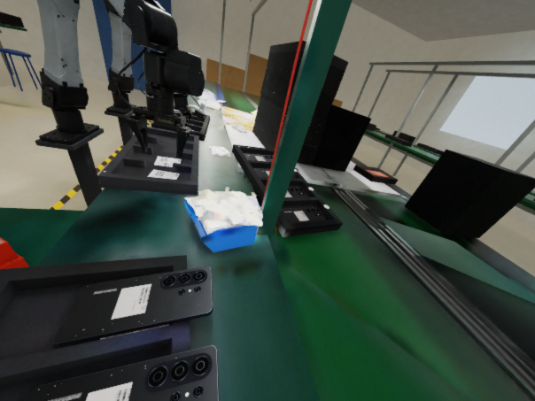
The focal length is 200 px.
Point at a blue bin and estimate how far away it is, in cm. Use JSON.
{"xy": [247, 235], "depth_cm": 42.4}
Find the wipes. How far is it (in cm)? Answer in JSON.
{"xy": [223, 206], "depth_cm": 42.8}
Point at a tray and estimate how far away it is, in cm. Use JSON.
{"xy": [291, 227], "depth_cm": 53.7}
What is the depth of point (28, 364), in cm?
19.0
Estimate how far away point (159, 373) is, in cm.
20.2
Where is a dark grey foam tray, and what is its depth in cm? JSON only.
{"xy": [118, 172], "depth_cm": 52.6}
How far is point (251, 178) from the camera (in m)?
0.678
